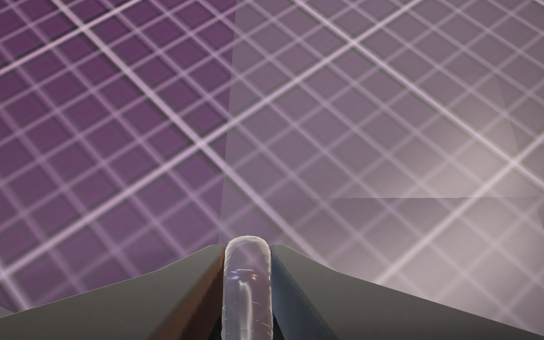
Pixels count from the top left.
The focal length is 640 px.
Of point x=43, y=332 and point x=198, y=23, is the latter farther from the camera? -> yes
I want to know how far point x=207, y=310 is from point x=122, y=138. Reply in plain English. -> 72 mm or so.
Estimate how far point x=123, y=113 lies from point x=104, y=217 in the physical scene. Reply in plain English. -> Just about 28 mm.
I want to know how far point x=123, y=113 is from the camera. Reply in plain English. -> Estimated at 151 mm.
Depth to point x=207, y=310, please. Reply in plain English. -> The camera is 85 mm from point x=207, y=310.
